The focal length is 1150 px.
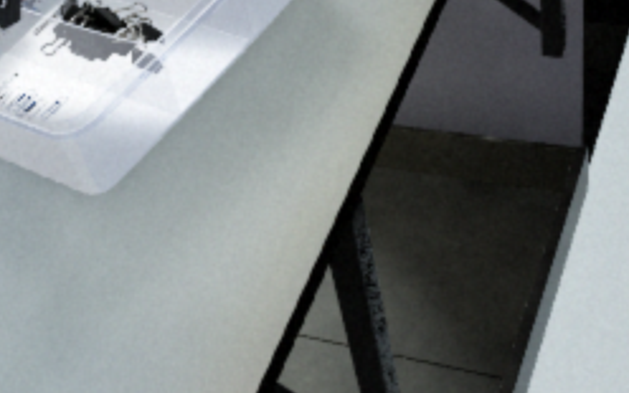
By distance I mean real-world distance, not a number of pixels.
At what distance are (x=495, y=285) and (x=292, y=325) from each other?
3.174 ft

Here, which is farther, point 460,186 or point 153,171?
point 460,186

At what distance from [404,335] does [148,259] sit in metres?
0.894

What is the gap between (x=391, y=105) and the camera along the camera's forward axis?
801 mm

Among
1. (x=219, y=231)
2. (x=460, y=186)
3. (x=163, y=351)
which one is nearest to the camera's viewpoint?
(x=163, y=351)

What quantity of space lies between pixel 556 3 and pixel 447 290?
1.508 ft

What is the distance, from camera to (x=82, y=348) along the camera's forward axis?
2.254 feet

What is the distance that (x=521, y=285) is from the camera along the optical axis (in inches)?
63.33

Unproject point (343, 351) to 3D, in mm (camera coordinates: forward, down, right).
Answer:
(1578, 212, 40)

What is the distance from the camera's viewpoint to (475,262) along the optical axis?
5.409 ft

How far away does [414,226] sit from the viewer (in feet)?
5.617

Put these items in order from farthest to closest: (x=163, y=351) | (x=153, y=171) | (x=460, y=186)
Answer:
(x=460, y=186) > (x=153, y=171) > (x=163, y=351)

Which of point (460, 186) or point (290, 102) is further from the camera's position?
point (460, 186)

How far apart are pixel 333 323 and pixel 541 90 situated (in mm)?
423

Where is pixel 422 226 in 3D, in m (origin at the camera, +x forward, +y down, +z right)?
(1.710, 0.045, 0.157)

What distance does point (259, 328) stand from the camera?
26.63 inches

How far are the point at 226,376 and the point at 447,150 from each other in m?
1.113

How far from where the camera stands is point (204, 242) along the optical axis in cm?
73.1

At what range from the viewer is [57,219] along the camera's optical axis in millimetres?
767

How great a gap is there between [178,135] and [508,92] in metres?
0.891

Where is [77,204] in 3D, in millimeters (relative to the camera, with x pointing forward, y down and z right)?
(774, 5, -161)

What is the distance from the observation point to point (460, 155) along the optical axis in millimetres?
1727
